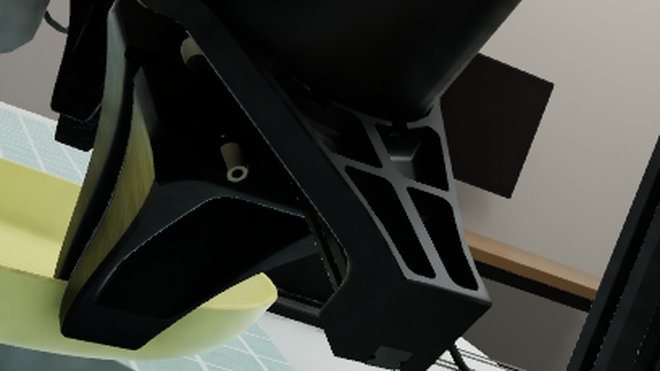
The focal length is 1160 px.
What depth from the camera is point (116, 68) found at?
23.7 centimetres

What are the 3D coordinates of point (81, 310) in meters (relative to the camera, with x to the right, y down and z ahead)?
(-0.055, 0.027, 0.252)

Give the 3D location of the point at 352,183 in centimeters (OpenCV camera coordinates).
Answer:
(0.4, 0.0, 18.7)

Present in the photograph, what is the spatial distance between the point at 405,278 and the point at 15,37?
0.220 ft

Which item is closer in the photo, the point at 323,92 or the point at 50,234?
the point at 323,92

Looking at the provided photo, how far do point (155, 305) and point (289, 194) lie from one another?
0.056 m

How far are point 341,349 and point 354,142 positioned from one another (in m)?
0.041

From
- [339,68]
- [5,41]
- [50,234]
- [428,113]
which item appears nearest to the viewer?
[5,41]

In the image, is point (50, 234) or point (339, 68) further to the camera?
point (50, 234)

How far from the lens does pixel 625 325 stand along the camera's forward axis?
0.458 meters

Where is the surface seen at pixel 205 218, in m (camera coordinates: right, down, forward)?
(-0.026, 0.007, 0.244)

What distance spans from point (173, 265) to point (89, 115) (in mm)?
387

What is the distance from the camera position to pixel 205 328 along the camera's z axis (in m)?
0.294

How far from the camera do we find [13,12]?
0.463 ft

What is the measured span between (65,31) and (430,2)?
0.629 metres

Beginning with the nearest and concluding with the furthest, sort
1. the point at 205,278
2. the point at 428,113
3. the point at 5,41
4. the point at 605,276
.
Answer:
the point at 5,41 < the point at 428,113 < the point at 205,278 < the point at 605,276

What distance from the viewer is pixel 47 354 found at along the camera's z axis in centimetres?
39.8

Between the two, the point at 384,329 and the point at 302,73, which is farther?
the point at 302,73

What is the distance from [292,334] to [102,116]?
0.465m

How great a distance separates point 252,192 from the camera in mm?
215

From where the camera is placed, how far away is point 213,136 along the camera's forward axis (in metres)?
0.215

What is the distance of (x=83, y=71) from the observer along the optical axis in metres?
0.630

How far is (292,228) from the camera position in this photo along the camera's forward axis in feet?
0.776
